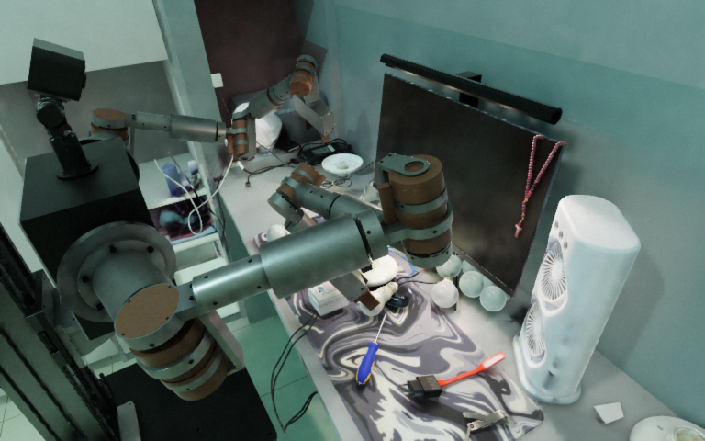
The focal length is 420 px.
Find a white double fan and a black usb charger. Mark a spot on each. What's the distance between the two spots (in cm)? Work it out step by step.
White double fan: at (560, 350), depth ≈ 69.1 cm
Black usb charger: at (427, 382), depth ≈ 76.9 cm
Offset in the image plane ≈ 21.9 cm
Depth offset = 76.9 - 69.1 = 7.8 cm
Total distance = sqrt(offset in the image plane^2 + depth offset^2) = sqrt(21.9^2 + 7.8^2) = 23.2 cm
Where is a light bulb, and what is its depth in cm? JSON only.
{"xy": [494, 295], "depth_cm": 91.3}
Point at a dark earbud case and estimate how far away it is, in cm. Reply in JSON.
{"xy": [397, 299], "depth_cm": 94.7}
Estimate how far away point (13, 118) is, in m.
1.346
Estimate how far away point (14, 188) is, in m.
1.295
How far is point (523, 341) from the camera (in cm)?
82.5
